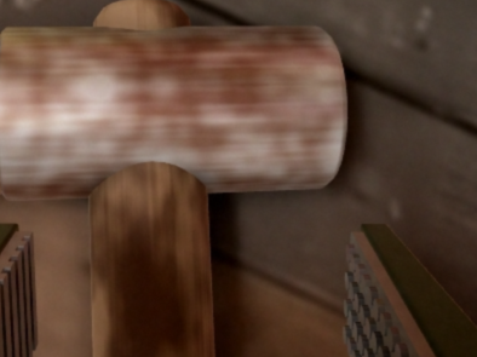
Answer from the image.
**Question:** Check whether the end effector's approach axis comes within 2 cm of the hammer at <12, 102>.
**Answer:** Nope.

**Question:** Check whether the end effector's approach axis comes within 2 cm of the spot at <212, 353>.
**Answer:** Nope.

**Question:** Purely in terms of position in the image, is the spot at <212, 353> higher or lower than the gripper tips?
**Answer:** Lower.

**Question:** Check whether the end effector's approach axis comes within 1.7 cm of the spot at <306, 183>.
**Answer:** Nope.

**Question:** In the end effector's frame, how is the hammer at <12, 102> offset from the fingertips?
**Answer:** 4.3 cm left, 2.4 cm up, 4.6 cm forward.

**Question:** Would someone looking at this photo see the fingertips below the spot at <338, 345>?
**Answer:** Nope.

